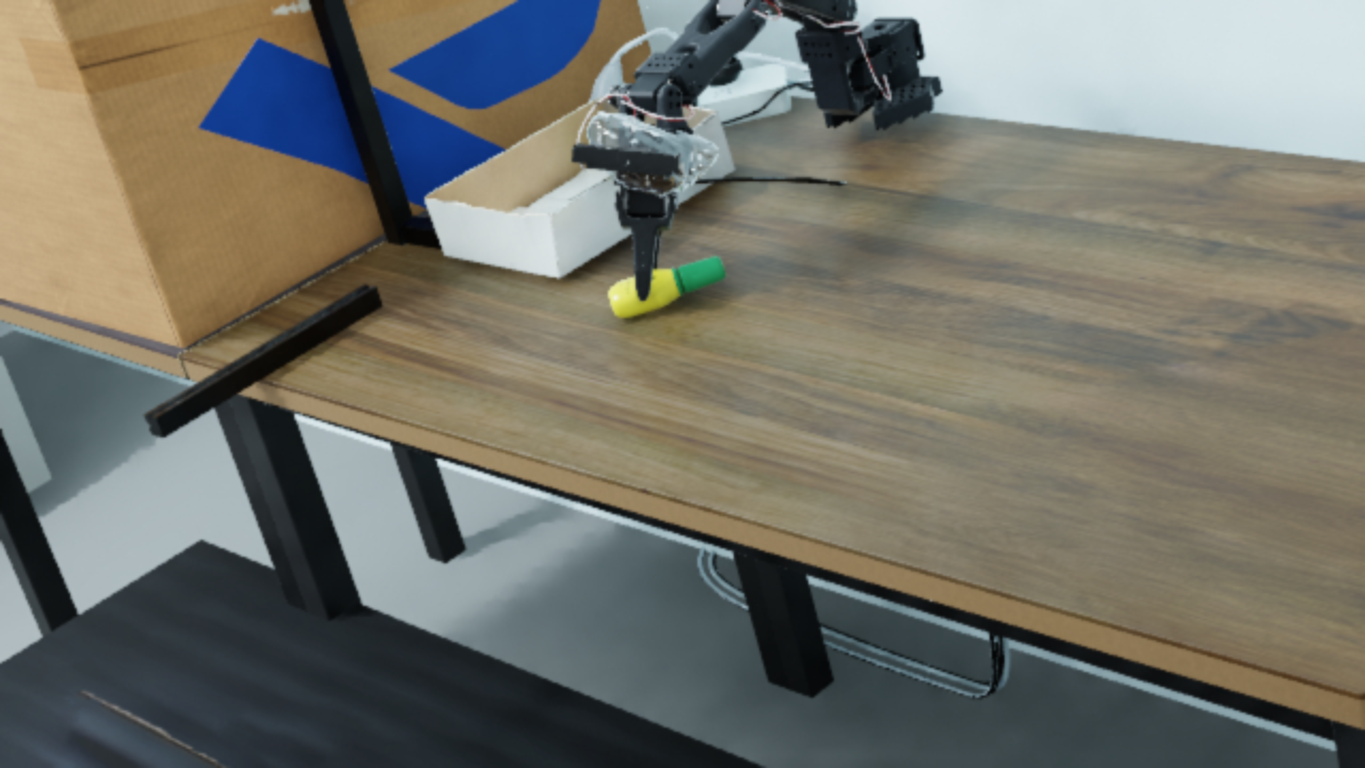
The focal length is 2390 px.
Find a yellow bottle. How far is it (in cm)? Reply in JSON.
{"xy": [670, 280], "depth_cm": 198.0}
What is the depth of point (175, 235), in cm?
214.9
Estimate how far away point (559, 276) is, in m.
2.092
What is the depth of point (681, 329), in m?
1.947
